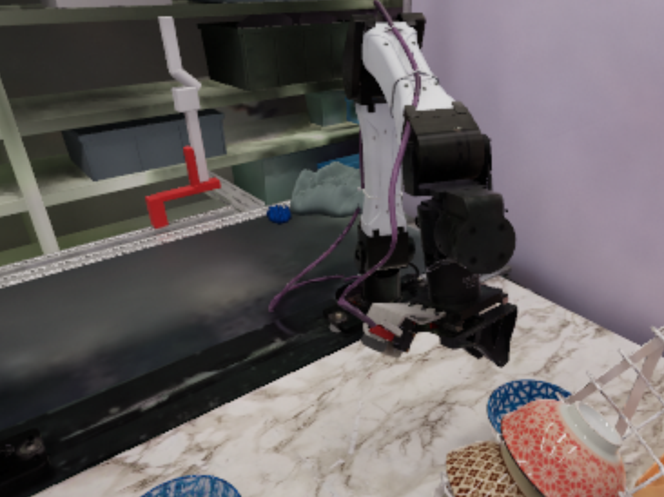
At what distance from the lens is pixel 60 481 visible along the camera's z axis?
0.64 metres

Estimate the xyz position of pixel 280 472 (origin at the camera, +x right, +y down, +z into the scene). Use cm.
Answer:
(-5.7, 26.0, 60.9)

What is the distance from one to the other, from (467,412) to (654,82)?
1.724ft

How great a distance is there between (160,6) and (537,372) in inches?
69.76

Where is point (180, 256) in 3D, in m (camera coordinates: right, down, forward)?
(-0.303, 0.019, 1.117)

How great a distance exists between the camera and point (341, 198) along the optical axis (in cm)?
126.0

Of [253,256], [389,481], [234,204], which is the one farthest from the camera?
[234,204]

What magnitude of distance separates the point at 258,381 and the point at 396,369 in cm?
19.7

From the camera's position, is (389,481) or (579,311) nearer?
(389,481)

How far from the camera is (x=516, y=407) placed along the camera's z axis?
2.064 feet

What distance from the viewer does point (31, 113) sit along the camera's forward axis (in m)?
1.93

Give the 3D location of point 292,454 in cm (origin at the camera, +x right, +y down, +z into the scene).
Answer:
(-4.4, 24.8, 63.1)

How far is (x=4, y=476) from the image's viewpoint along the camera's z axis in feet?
2.03

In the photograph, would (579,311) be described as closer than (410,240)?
No

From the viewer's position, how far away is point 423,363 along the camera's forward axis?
760 mm

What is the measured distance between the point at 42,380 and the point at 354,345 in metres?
0.45

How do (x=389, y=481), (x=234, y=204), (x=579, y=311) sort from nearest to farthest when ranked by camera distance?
(x=389, y=481) → (x=579, y=311) → (x=234, y=204)

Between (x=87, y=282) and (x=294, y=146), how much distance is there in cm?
146.0

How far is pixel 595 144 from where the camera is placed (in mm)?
791

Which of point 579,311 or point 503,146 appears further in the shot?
point 503,146

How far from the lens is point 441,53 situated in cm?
103.2

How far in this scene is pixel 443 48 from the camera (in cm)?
102.5

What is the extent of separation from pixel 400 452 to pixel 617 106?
1.931ft
